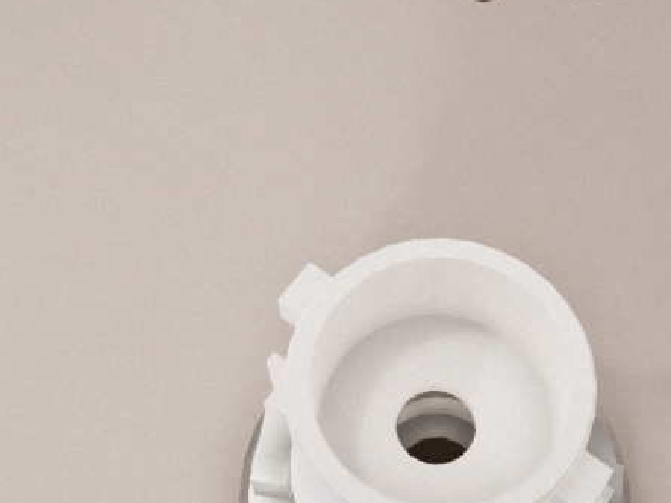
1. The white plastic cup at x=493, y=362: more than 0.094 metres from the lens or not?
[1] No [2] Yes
[2] Yes
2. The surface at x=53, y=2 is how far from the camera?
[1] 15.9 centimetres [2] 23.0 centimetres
[2] 23.0 centimetres
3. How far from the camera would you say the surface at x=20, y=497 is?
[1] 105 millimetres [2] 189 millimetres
[2] 189 millimetres
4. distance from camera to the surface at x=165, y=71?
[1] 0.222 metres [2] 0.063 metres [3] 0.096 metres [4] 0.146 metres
[1] 0.222 metres
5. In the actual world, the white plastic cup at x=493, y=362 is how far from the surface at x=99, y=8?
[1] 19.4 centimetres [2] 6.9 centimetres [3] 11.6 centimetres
[3] 11.6 centimetres
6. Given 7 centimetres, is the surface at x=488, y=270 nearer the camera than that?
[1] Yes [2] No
[2] No
